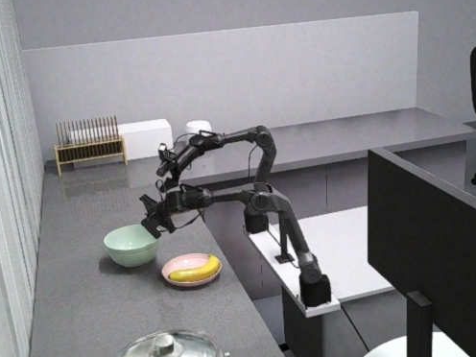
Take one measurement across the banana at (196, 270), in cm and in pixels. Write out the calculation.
Real span ≈ 15.5 cm
Endpoints: (176, 281), (218, 260)
Apparent span = √((218 − 176)² + (281 − 260)²) = 47 px
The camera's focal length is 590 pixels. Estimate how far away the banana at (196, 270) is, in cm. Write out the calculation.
Distance = focal length × real span ÷ apparent span = 590 × 15.5 ÷ 47 = 194.6 cm
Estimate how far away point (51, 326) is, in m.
1.654
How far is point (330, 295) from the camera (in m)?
1.846
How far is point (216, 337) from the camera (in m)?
1.551
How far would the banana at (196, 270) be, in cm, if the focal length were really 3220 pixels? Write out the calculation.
Distance = focal length × real span ÷ apparent span = 3220 × 15.5 ÷ 47 = 1061.9 cm
